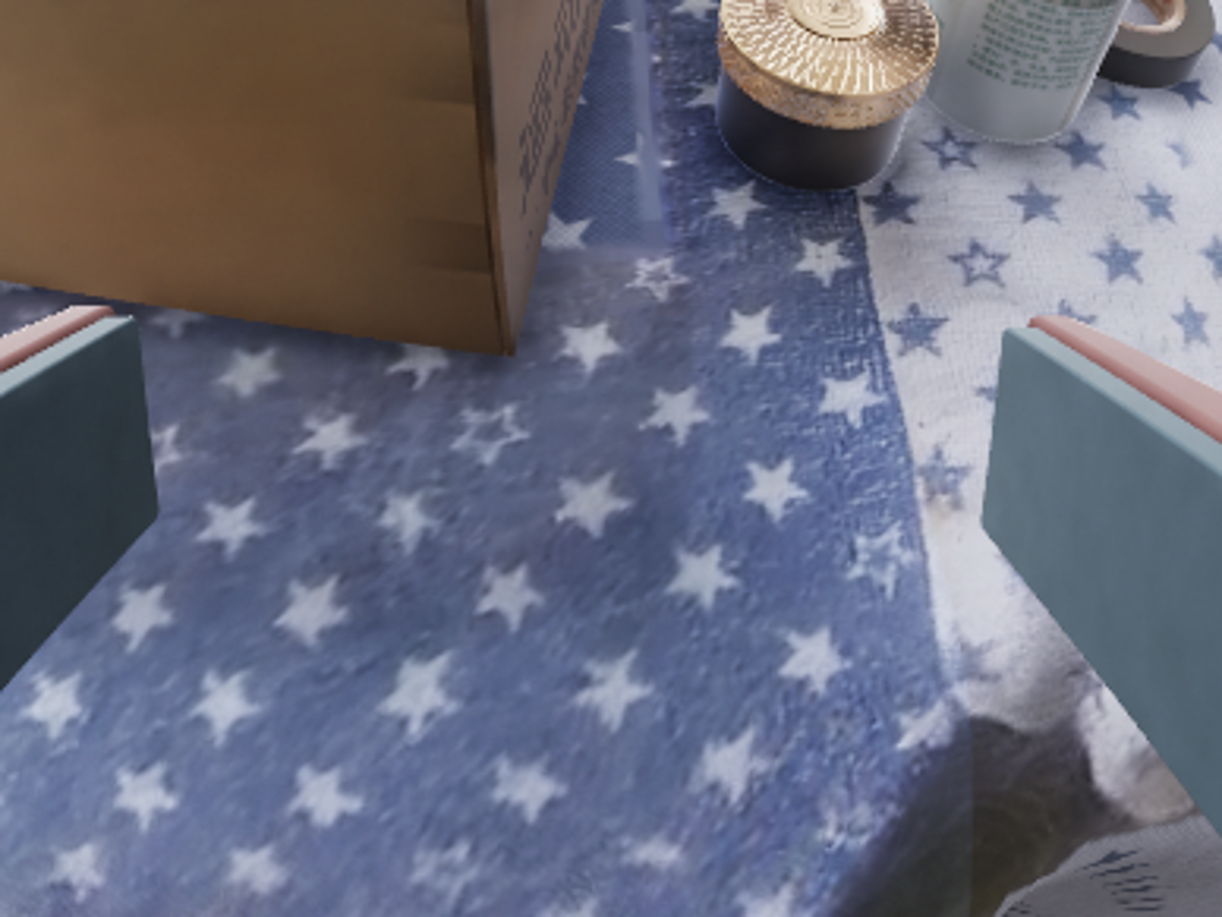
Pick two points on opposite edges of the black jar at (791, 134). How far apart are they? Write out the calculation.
True size ≈ 4.4 cm
Endpoints: (715, 115), (891, 160)
Apparent size = √((891 - 715)² + (160 - 115)²) = 182 px
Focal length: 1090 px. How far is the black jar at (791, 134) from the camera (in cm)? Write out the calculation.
Distance from the camera = focal length · true size / apparent size = 1090 · 4.4 / 182 = 26.4 cm
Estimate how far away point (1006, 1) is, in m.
0.233
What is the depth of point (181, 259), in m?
0.218
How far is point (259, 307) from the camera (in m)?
0.230
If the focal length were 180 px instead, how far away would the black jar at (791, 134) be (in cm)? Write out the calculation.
Distance from the camera = focal length · true size / apparent size = 180 · 4.4 / 182 = 4.4 cm
